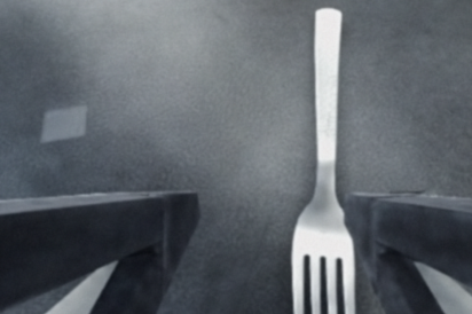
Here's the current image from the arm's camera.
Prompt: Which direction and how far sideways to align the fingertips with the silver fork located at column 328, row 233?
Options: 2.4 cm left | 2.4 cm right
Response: 2.4 cm right

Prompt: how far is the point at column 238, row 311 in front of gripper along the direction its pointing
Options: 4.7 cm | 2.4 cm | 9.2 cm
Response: 2.4 cm

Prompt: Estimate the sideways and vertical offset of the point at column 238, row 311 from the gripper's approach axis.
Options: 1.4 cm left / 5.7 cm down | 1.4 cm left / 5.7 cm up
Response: 1.4 cm left / 5.7 cm down

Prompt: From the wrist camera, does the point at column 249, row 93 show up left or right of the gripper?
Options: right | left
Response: left

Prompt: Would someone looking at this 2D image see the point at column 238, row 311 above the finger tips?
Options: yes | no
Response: no

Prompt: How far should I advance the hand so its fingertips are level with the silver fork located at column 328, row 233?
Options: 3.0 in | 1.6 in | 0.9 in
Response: 1.6 in

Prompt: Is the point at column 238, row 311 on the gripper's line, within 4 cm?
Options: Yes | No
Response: No

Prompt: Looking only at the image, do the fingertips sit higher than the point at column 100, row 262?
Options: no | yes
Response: yes

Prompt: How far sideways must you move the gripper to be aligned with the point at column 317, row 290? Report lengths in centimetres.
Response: 1.8 cm right

